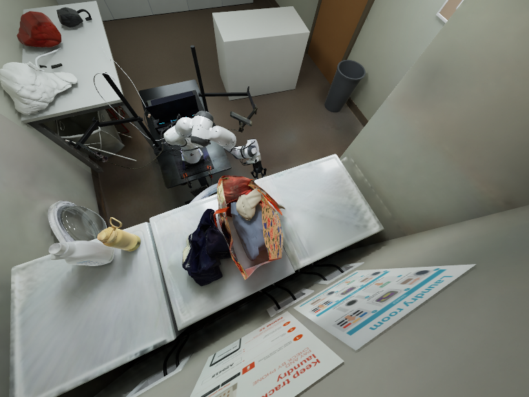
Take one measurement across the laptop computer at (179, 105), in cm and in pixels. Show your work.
True size ~ 39.8 cm
Endpoints: (150, 113), (196, 102)
Size in pixels = sqrt((196 - 150)**2 + (113 - 102)**2) = 47 px
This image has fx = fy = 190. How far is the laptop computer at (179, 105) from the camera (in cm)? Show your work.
Distance = focal length * true size / size in pixels = 190 * 39.8 / 47 = 160.9 cm
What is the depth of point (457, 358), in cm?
28.6
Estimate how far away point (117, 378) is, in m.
1.506
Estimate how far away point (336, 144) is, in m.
2.966
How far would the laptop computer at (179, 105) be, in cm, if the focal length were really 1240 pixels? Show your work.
Distance = focal length * true size / size in pixels = 1240 * 39.8 / 47 = 1050.0 cm
